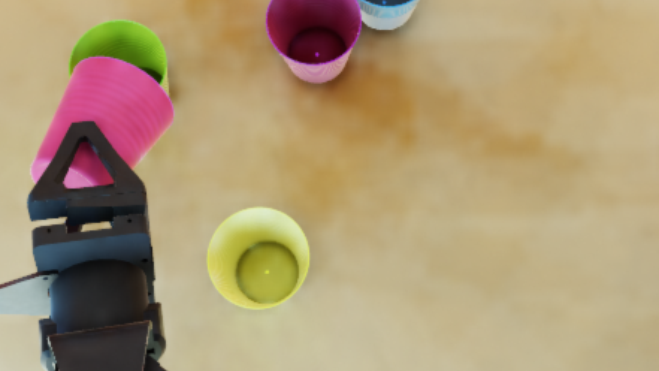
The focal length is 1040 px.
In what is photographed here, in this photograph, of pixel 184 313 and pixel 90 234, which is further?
pixel 184 313

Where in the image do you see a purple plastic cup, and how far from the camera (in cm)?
(301, 6), 86.9 cm

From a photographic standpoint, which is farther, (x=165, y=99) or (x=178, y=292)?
(x=178, y=292)

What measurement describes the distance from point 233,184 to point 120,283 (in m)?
0.27

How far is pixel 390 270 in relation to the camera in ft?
2.82

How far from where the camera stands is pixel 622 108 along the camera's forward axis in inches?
34.85

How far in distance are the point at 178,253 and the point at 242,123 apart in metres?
0.12

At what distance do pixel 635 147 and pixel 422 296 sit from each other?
224mm

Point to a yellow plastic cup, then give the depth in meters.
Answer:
(250, 274), 0.861 meters

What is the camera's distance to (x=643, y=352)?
0.84 metres

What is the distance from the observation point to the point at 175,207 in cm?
87.6

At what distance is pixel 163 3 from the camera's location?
0.92 meters

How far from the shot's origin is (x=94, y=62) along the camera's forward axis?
70.1 centimetres

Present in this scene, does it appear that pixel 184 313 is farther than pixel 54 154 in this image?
Yes

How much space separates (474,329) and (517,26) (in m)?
0.27

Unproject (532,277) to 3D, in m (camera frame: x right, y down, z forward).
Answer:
(0.168, 0.076, 0.856)

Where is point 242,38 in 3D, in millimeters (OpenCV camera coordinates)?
(-76, -128, 906)

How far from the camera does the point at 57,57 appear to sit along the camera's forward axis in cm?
90.6

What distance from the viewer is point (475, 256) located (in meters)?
0.86
